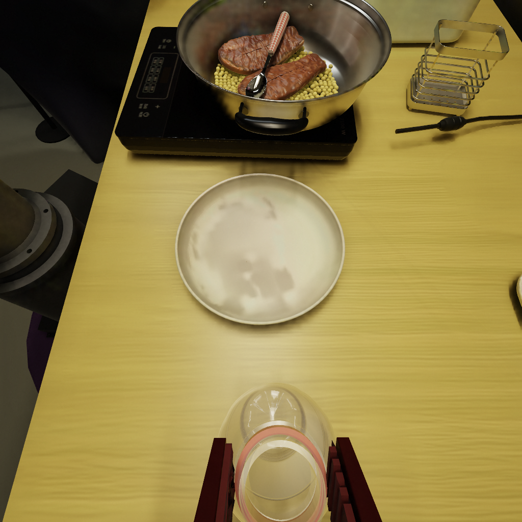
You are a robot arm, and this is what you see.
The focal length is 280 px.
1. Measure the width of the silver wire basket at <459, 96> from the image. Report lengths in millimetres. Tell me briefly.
Around 101 mm across.
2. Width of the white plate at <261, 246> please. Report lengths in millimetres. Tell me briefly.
Around 213 mm, I'd say.
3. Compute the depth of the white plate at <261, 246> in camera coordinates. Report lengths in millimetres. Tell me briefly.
About 376 mm from the camera.
